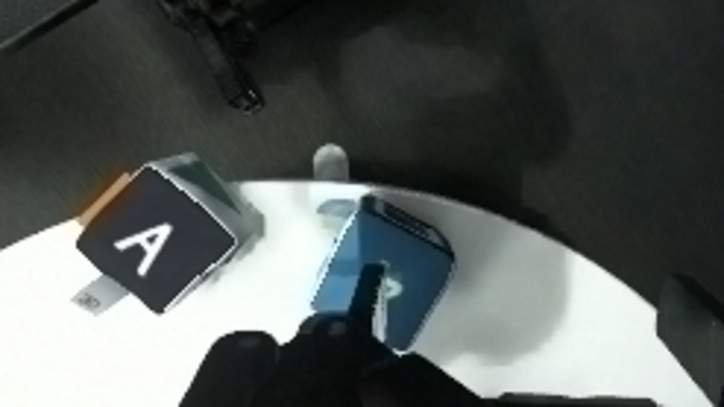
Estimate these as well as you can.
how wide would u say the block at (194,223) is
approximately 8.4 centimetres
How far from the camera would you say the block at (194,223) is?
approximately 31.9 centimetres
